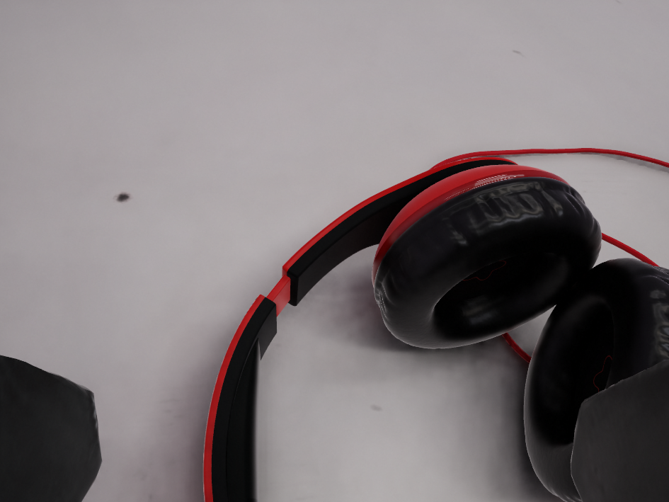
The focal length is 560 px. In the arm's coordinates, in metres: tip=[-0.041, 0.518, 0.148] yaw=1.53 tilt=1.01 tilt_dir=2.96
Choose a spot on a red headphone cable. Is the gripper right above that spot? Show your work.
Red headphone cable: at (585, 149)
Where the gripper would land: below the picture
Offset right in the picture ≈ 0.185 m
Offset up in the picture ≈ 0.247 m
Picture right, in the arm's axes = (cos(yaw), sin(yaw)) = (cos(1.53), sin(1.53)) = (0.041, 0.999)
Picture up, in the arm's axes = (-sin(yaw), cos(yaw)) = (-0.999, 0.041)
Move = offset right × picture right + offset up × picture up = 0.185 × (0.041, 0.999) + 0.247 × (-0.999, 0.041) = (-0.239, 0.195) m
Goal = tip + move = (-0.041, 0.518) + (-0.239, 0.195) = (-0.280, 0.713) m
Distance to move = √((-0.239)² + 0.195²) = 0.308 m
Lined up (within 0.02 m)? 0.308 ≥ 0.02, so no
